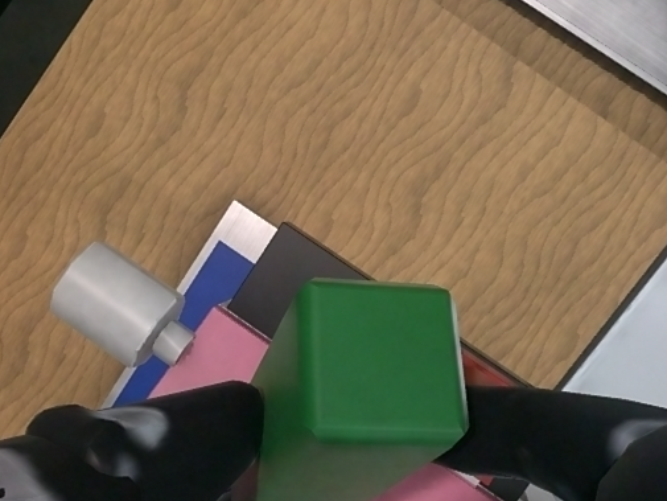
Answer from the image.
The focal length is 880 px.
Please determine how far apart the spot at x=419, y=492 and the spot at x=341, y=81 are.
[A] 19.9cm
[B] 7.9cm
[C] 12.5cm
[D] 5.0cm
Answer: A
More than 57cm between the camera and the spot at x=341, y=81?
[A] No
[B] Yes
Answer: A
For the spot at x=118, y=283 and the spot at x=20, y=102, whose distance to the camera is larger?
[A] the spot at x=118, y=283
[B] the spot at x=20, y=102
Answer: B
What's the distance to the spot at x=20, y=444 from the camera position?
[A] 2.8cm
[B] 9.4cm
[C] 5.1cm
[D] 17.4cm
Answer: B
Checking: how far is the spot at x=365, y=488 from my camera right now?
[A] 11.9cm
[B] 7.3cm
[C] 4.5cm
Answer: A
